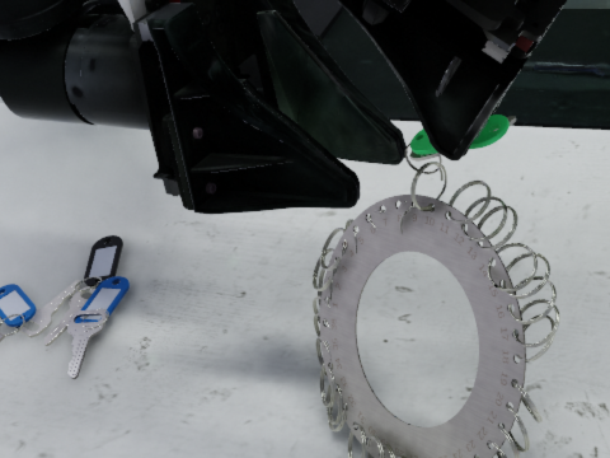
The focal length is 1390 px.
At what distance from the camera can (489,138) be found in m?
0.604

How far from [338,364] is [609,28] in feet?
1.200

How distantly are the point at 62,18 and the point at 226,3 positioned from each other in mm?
84

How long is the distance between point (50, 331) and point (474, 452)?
1.063ft

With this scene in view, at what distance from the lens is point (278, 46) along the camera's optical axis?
683 mm

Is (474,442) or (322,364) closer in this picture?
(474,442)

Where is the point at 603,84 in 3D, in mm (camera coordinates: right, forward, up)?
(194, 905, 94)

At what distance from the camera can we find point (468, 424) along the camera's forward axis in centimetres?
64.7

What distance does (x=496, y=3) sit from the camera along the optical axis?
52.6 cm

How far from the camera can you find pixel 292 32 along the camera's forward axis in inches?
26.65

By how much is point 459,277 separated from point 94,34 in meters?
0.218

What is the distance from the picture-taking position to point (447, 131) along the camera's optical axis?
0.604 m

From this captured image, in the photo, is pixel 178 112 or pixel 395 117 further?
pixel 395 117

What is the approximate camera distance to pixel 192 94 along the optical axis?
63.6cm

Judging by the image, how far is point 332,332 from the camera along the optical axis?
718mm

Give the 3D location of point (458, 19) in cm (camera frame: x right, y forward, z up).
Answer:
(6.0, 54.7, 8.2)

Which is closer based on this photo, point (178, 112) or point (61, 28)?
point (178, 112)
